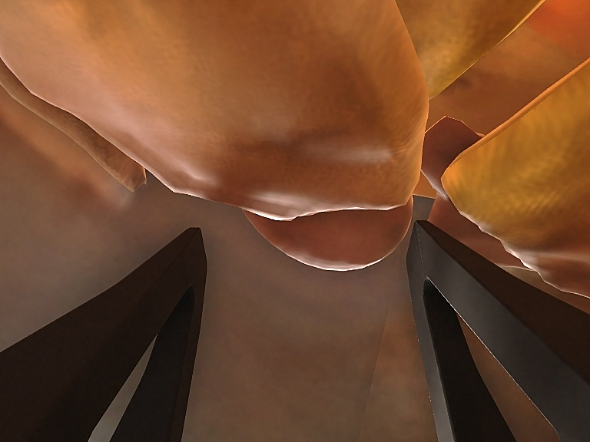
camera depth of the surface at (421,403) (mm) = 109
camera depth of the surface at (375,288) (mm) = 123
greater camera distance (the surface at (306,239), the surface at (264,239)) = surface at (264,239)
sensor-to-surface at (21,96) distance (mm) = 79
